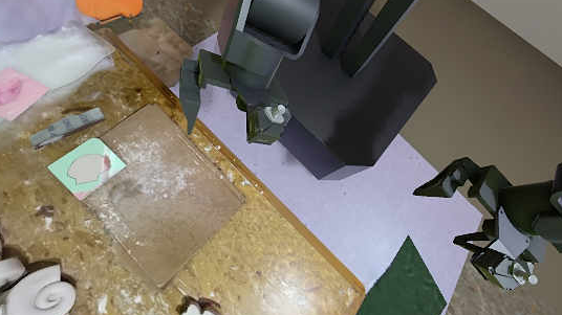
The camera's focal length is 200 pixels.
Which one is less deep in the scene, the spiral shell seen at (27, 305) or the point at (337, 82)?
spiral shell seen at (27, 305)
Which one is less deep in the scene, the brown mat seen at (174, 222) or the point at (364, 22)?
brown mat seen at (174, 222)
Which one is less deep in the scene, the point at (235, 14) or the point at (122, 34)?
point at (235, 14)
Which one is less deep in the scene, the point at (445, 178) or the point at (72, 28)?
point at (445, 178)
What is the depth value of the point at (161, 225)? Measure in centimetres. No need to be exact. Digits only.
37
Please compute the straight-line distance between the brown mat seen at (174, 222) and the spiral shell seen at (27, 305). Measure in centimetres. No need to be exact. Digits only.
19
